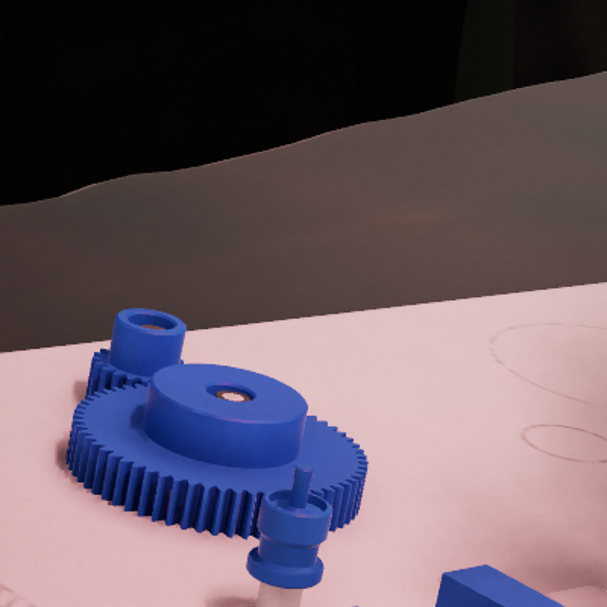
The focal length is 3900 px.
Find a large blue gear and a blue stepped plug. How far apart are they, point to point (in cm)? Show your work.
Large blue gear: at (161, 433), depth ≈ 80.0 cm
Blue stepped plug: at (284, 513), depth ≈ 73.2 cm
Gap across the image ≈ 3.1 cm
Depth gap = 80.0 - 73.2 = 6.8 cm
Straight-line distance = √(gap across the image² + depth gap²) = √(3.1² + 6.8²) = 7.5 cm
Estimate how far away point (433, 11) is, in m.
1.975
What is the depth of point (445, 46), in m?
1.993
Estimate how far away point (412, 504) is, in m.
0.825
